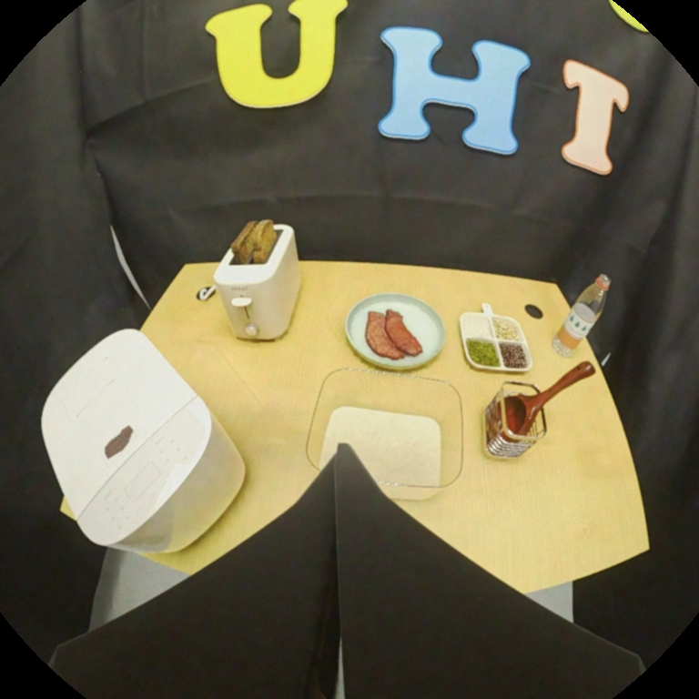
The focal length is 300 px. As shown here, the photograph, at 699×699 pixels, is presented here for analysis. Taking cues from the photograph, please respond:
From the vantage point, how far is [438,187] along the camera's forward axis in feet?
2.28

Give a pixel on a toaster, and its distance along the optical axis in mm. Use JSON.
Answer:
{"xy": [266, 307], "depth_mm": 552}

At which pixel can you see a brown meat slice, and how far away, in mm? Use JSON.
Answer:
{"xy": [394, 336], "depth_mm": 605}

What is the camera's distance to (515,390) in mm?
545

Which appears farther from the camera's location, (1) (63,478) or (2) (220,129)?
(2) (220,129)

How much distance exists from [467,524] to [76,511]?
53.7cm

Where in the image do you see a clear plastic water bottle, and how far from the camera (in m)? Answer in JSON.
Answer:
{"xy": [595, 292], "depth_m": 0.461}

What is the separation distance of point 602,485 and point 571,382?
26.4 centimetres

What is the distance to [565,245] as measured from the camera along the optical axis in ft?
2.30

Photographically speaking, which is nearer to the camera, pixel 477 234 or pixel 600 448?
pixel 600 448

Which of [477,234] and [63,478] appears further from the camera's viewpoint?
[477,234]

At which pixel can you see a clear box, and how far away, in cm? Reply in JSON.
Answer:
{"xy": [425, 400], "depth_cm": 46.4}

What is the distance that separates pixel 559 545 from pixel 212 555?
55.9 centimetres

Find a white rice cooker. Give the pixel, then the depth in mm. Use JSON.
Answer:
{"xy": [166, 450], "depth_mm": 272}

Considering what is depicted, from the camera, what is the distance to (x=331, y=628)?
43mm

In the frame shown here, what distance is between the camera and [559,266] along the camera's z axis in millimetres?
748

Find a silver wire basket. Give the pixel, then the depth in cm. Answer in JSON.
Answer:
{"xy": [490, 445], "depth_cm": 46.0}

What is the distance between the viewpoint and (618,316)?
796mm

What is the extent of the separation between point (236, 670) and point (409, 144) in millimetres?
829

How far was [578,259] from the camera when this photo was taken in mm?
708

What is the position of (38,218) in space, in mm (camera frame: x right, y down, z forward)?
(-875, -368, 461)

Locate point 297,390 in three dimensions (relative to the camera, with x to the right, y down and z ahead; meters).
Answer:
(-0.098, 0.075, 0.552)

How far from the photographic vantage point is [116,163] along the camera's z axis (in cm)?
60.6
